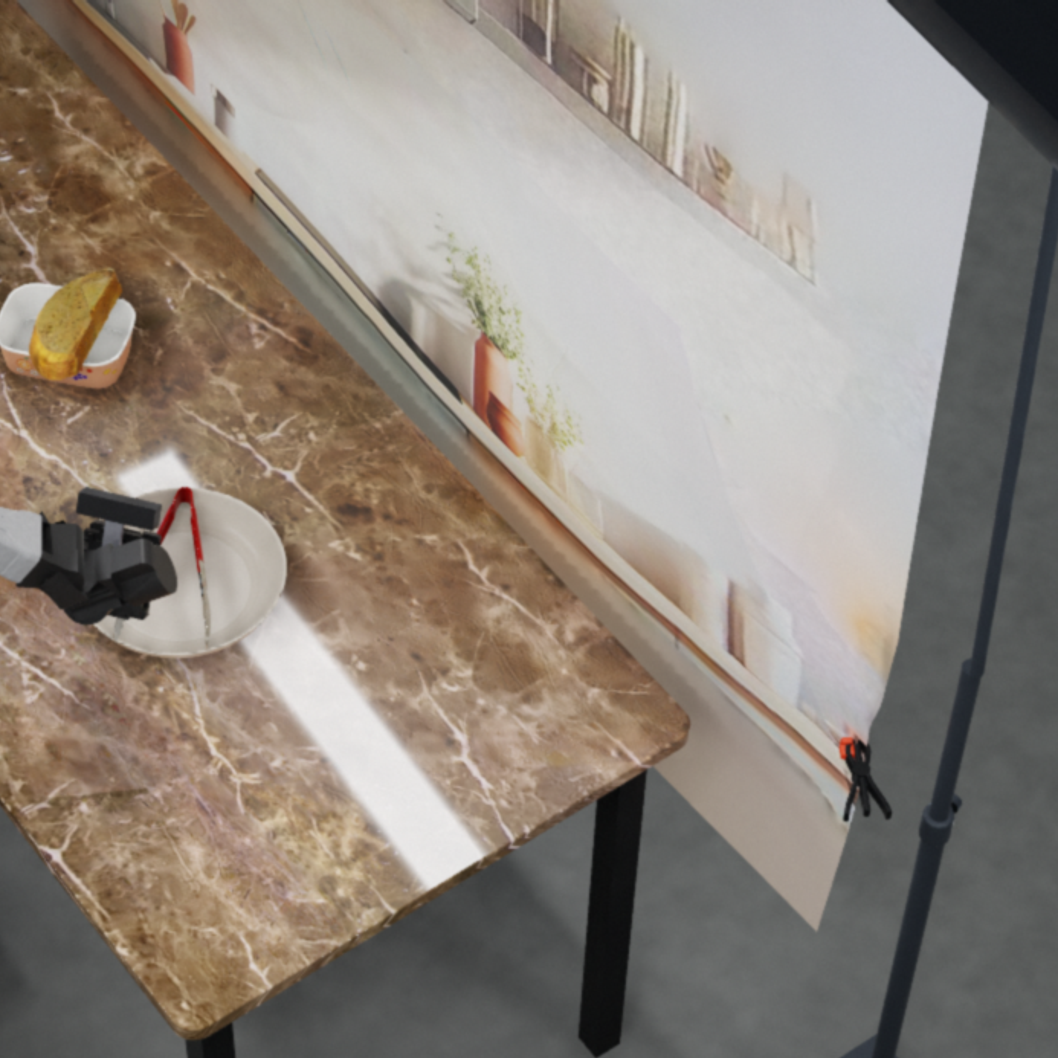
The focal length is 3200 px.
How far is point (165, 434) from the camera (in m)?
3.944
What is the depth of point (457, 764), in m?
3.656
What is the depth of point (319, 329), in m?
4.062
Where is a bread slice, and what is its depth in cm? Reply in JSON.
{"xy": [78, 330], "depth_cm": 393.5}
